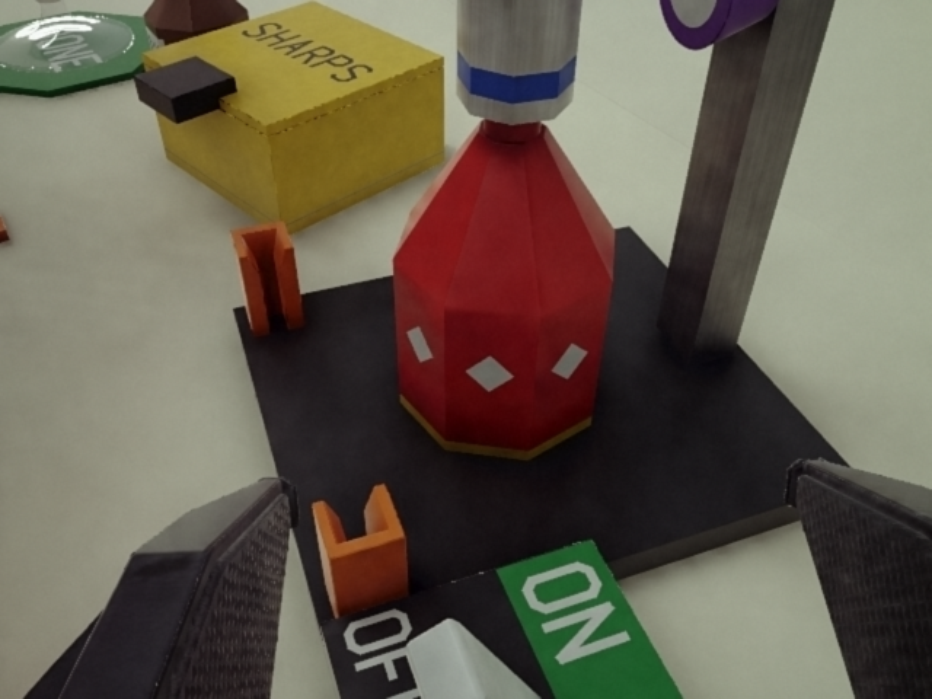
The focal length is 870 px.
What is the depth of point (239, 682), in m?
0.078
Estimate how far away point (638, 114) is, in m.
0.408
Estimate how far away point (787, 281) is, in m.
0.310
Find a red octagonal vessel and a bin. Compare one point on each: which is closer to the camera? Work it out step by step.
Red octagonal vessel: at (494, 216), depth ≈ 19.6 cm
Bin: at (248, 125), depth ≈ 30.5 cm
Depths: 19.6 < 30.5
Closer to the camera: red octagonal vessel
